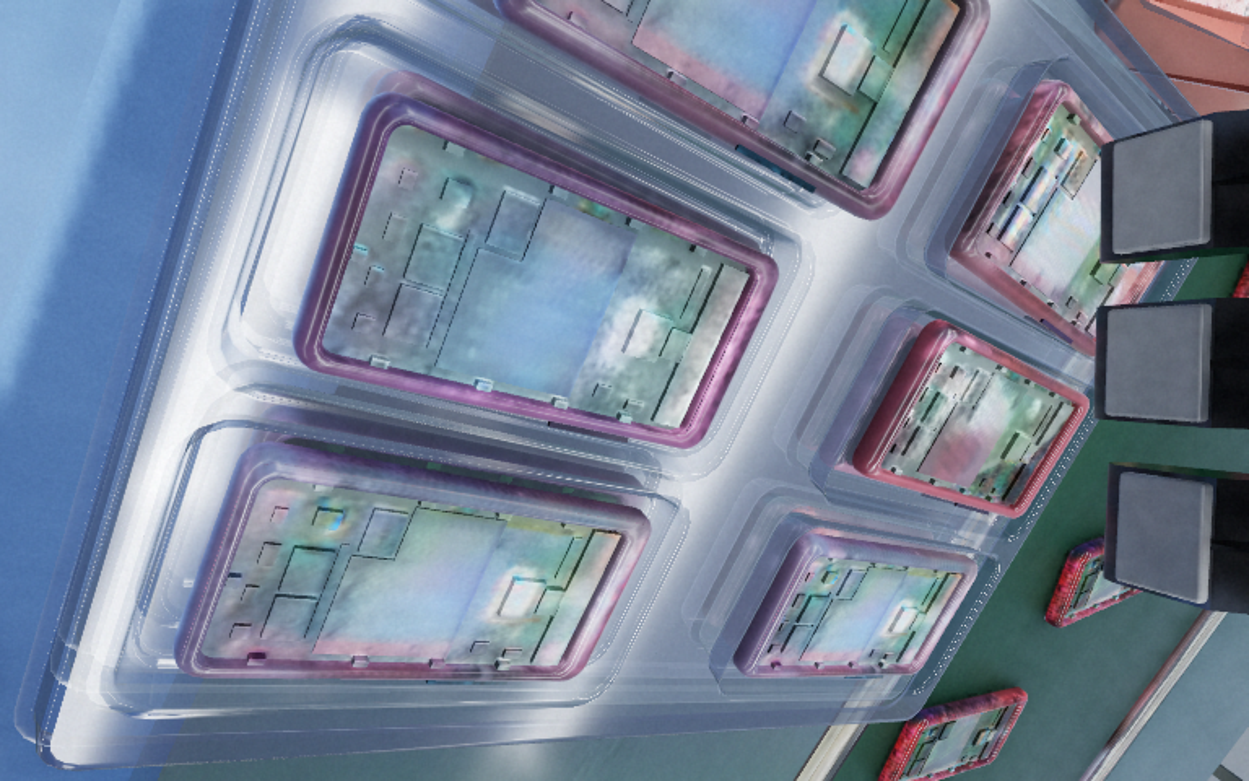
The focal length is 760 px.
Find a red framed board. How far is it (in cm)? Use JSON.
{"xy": [999, 461], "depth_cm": 32.6}
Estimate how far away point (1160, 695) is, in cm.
70.0
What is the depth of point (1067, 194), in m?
0.273
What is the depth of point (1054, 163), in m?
0.263
